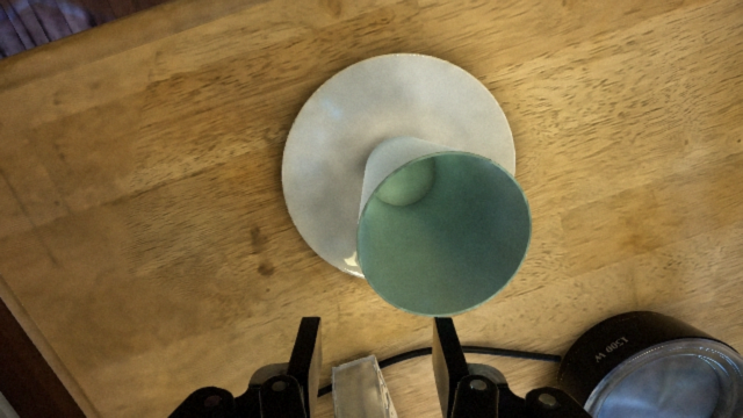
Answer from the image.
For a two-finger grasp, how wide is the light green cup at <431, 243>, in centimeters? Approx. 9.0 cm.
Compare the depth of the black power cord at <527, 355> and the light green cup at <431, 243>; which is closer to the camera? The light green cup.
